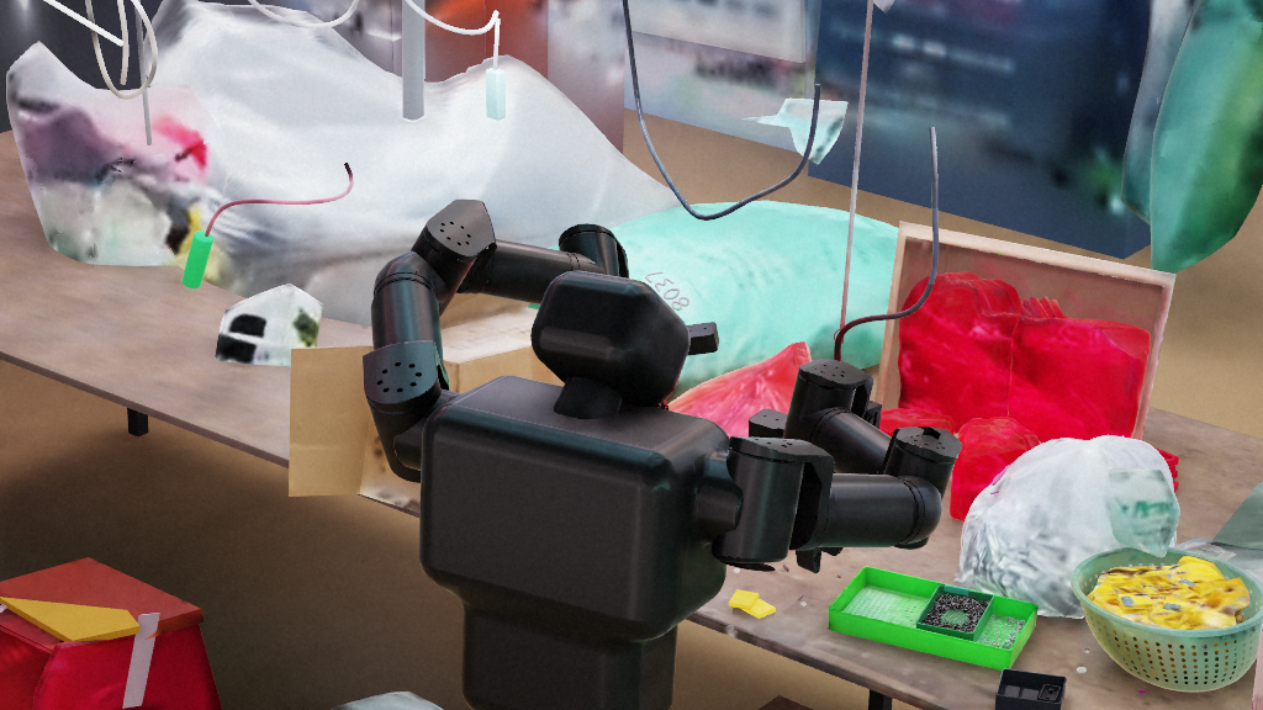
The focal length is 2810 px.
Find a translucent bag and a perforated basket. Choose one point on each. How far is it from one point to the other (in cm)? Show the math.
Translucent bag: pixel (1156, 525), depth ≈ 374.1 cm
Perforated basket: pixel (1242, 632), depth ≈ 356.4 cm
Difference across the image ≈ 14.7 cm
Depth difference = 374.1 - 356.4 = 17.7 cm
Distance = sqrt(difference across the image^2 + depth difference^2) = sqrt(14.7^2 + 17.7^2) = 23.0 cm
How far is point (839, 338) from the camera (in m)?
3.771
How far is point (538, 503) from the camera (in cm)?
314.7
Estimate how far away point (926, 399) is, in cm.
430.9
